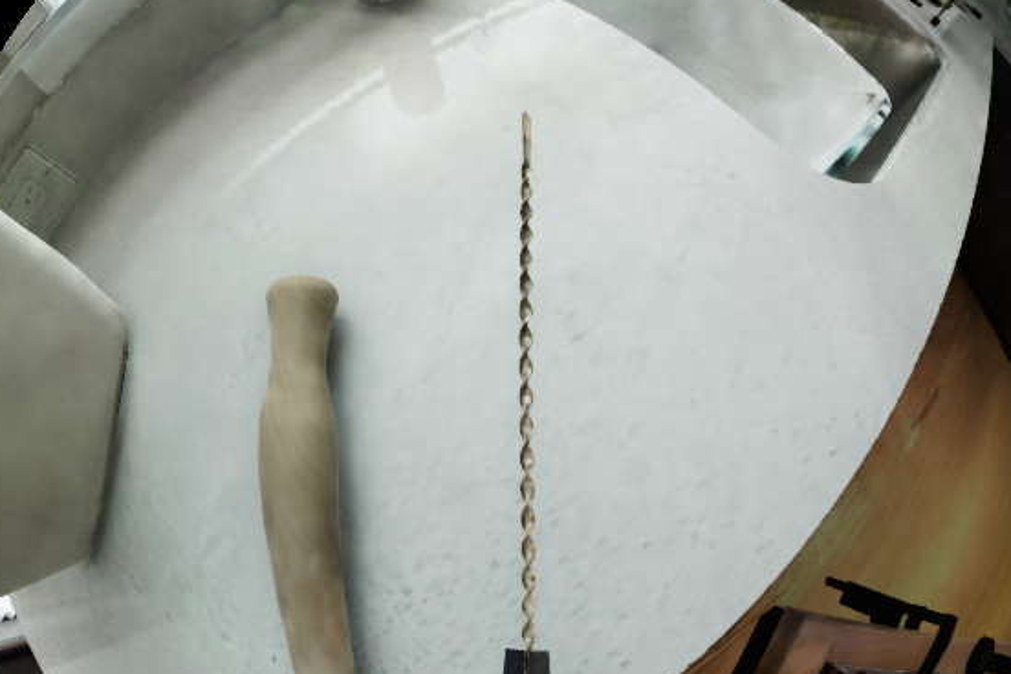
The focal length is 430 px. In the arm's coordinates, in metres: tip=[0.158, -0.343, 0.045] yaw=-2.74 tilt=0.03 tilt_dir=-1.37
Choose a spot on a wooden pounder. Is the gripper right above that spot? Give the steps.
Wooden pounder: at (314, 612)
Where the gripper would land: (526, 611)
Offset right in the image ≈ -0.092 m
Offset up in the image ≈ 0.004 m
Image right, in the arm's axes = (cos(yaw), sin(yaw)) = (cos(-2.74), sin(-2.74)) = (-0.920, -0.391)
Image up, in the arm's axes = (-sin(yaw), cos(yaw)) = (0.391, -0.920)
Move = offset right × image right + offset up × image up = -0.092 × (-0.920, -0.391) + 0.004 × (0.391, -0.920) = (0.086, 0.032) m
Target = tip + move = (0.158, -0.343) + (0.086, 0.032) = (0.244, -0.311) m
Distance to move = √(0.086² + 0.032²) = 0.092 m
Lined up (within 0.02 m)? 0.092 ≥ 0.02, so no
